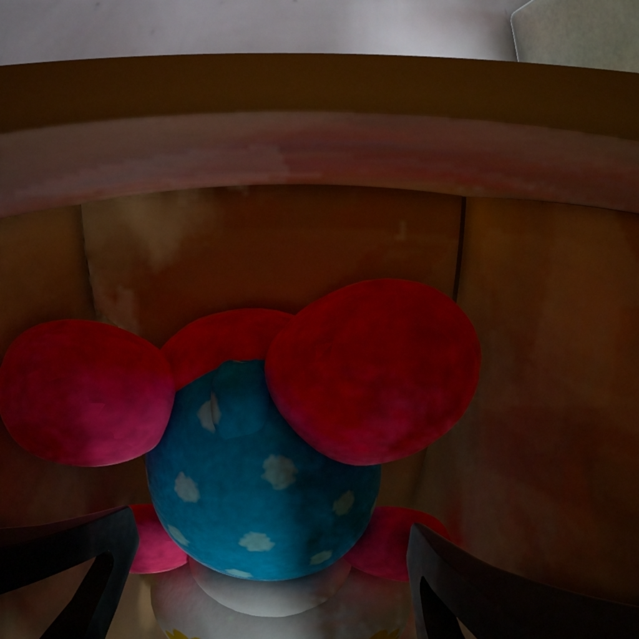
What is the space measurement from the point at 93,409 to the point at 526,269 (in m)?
0.095

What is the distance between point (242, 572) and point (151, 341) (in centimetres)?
8.0

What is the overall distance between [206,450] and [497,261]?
0.083 metres

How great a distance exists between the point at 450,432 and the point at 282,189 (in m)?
0.096

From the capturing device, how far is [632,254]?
3.2cm

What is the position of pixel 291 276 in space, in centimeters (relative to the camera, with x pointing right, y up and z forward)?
(-0.8, 1.3, 9.7)

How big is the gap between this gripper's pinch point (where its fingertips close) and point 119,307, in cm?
8.8

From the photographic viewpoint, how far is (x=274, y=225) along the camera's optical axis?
9.1 cm

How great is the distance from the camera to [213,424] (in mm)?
66

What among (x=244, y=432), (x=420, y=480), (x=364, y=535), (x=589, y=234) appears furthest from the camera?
(x=420, y=480)

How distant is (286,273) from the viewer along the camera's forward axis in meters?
0.097

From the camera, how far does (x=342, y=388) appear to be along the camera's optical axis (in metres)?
0.053

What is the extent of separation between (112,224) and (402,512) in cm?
13.1

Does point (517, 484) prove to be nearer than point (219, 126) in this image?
No

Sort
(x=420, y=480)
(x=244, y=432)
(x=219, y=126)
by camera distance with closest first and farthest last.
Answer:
1. (x=219, y=126)
2. (x=244, y=432)
3. (x=420, y=480)

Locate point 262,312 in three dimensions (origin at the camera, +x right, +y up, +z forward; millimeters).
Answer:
(-15, 2, 86)

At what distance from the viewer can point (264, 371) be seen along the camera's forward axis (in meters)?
0.071

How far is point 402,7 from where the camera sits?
7.1 centimetres

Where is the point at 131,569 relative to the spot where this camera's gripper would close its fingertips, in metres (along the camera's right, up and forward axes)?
(-0.050, -0.027, 0.008)

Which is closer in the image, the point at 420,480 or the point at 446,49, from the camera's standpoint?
the point at 446,49

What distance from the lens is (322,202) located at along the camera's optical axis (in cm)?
8.9

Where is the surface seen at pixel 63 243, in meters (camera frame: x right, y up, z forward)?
(-0.082, 0.024, 0.082)

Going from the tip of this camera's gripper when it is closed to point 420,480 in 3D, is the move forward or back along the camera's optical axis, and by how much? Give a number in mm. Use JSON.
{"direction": "forward", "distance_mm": 63}

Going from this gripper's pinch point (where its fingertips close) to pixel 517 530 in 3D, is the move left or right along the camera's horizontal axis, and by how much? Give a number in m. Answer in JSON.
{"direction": "right", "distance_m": 0.061}

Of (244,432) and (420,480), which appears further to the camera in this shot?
(420,480)

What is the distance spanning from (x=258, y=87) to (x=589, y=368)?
0.061 metres

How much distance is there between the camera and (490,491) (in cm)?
7.3
